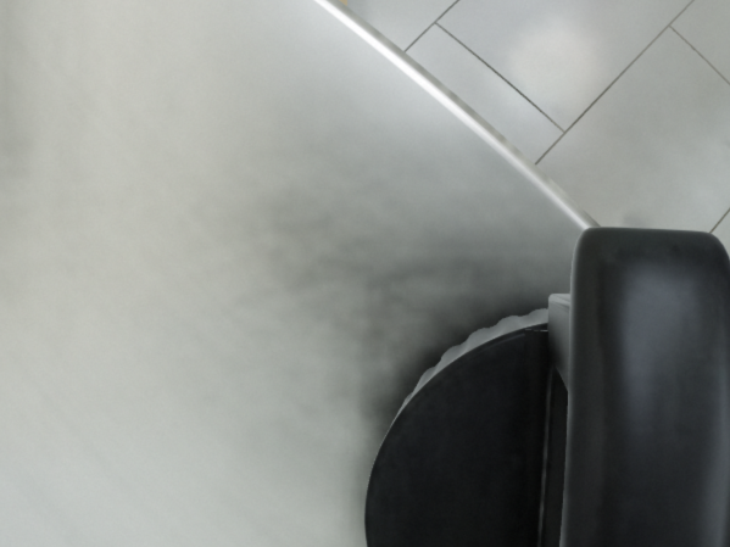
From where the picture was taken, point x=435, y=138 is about 105 millimetres away.
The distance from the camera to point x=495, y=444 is 82 millimetres.
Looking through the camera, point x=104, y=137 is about 117 millimetres away.
